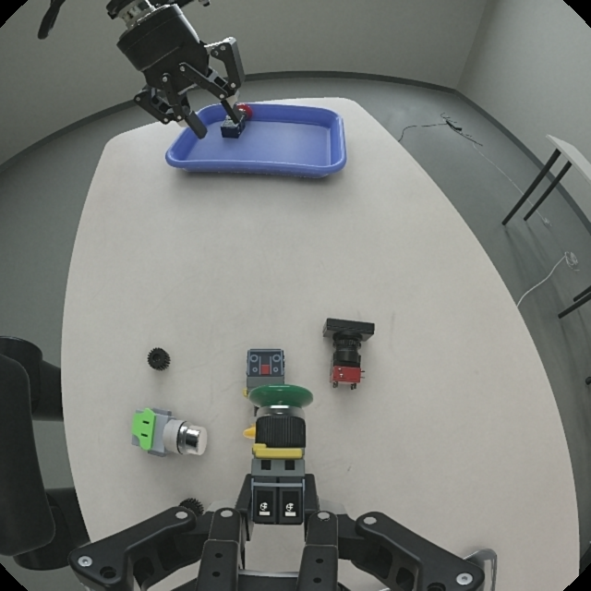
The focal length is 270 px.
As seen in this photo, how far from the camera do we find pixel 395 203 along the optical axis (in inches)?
14.71

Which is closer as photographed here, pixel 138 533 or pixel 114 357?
pixel 138 533

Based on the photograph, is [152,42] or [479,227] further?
[479,227]

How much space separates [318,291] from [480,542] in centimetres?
35.7

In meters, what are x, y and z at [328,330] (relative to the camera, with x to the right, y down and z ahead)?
(0.030, 0.032, 0.248)

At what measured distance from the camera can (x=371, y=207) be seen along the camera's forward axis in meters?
0.365

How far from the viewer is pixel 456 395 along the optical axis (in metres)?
0.248

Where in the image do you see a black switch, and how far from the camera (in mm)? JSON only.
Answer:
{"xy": [348, 347], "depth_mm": 244}

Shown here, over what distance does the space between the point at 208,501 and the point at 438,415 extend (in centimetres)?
24.0

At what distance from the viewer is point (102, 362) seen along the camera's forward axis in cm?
24.3

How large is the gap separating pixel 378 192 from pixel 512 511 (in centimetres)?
47.6

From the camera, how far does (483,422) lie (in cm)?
23.3

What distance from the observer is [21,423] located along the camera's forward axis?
0.199 meters

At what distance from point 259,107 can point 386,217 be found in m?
0.337

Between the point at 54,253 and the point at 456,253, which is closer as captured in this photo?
the point at 456,253

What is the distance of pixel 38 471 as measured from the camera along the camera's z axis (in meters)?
0.191

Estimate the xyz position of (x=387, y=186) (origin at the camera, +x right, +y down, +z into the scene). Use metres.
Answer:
(0.144, -0.172, 0.392)

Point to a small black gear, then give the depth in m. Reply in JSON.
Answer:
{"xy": [155, 355], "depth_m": 0.244}

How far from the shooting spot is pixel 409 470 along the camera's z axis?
212 mm

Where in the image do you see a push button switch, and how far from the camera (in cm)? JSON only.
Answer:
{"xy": [279, 452], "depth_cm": 12.0}
